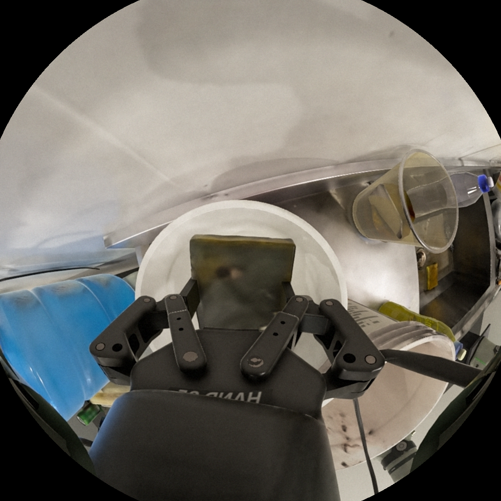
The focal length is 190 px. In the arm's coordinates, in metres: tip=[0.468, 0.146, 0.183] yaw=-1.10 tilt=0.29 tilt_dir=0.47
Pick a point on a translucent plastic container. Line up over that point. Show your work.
Translucent plastic container: pixel (431, 207)
Going straight down, the gripper lands at: (247, 264)
Offset right in the image ≈ 0.310 m
Offset up in the image ≈ 0.100 m
Image right, in the arm's axes = (cos(yaw), sin(yaw)) = (cos(-1.10), sin(-1.10)) = (0.454, -0.891)
Image up, in the arm's axes = (-sin(yaw), cos(yaw)) = (0.891, 0.454)
Move = offset right × image right + offset up × image up = 0.310 × (0.454, -0.891) + 0.100 × (0.891, 0.454) = (0.230, -0.231) m
New position = tip + move = (0.468, 0.146) + (0.230, -0.231) = (0.698, -0.085) m
Distance to move = √(0.230² + (-0.231)²) = 0.326 m
Lined up before the move (within 0.02 m)? 0.326 ≥ 0.02, so no
